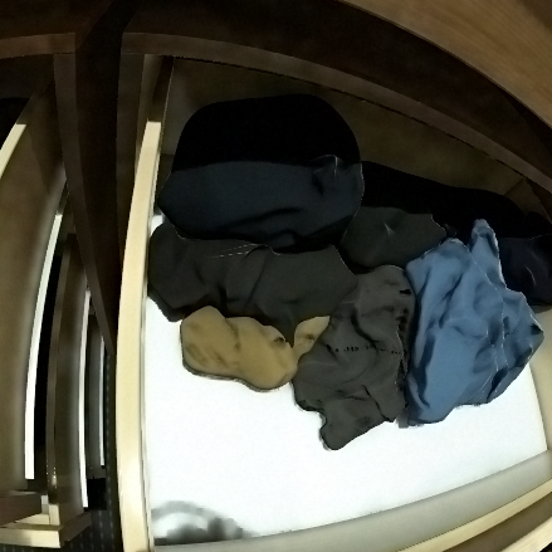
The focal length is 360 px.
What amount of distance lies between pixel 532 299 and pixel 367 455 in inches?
13.62

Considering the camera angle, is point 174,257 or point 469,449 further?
point 469,449

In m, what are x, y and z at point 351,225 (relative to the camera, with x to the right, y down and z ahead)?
(0.082, -0.056, 0.383)

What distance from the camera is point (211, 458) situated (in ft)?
0.88

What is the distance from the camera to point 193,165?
1.027 feet

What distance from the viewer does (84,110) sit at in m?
0.30

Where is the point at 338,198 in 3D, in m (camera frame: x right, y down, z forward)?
(0.055, -0.070, 0.309)

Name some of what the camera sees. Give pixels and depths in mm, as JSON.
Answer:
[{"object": "blue cloth", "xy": [460, 318], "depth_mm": 317}]

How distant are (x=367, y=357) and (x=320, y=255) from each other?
11.1cm

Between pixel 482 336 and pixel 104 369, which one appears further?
pixel 104 369

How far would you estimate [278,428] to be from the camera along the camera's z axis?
300 millimetres

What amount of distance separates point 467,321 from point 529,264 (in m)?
0.21

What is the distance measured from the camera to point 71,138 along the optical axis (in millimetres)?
297

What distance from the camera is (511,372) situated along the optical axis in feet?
1.31

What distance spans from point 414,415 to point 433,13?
340 millimetres

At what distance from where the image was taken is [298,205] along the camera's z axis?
31.1cm

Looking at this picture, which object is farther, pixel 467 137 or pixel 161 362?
pixel 467 137

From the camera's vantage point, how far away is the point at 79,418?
17.83 inches
